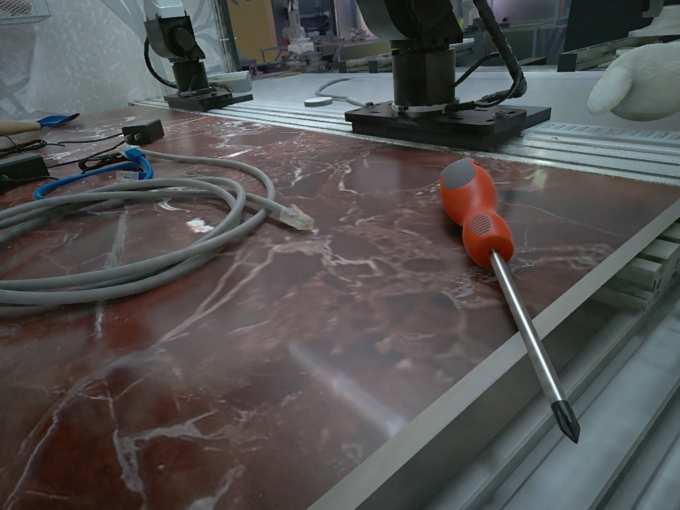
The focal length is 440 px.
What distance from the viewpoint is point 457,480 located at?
16.5cm

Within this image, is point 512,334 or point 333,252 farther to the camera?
point 333,252

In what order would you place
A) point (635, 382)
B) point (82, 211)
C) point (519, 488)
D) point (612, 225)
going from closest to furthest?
point (519, 488) → point (635, 382) → point (612, 225) → point (82, 211)

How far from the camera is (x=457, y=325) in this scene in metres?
0.177

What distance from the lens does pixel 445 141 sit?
43.0 cm

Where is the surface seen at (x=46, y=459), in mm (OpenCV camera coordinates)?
(-94, 65, 139)

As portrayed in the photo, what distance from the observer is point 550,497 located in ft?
0.511

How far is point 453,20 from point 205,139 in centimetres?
34.4

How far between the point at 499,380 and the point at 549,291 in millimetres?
86

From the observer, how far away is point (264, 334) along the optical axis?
0.186 metres

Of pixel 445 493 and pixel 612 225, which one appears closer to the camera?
pixel 445 493

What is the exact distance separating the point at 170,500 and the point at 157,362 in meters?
0.066

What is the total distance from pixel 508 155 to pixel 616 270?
0.177 meters

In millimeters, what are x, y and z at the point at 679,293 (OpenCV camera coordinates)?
(207, 23, 266)

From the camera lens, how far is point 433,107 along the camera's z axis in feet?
1.430

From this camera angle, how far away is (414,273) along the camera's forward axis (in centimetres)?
21.8

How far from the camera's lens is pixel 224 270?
242 millimetres
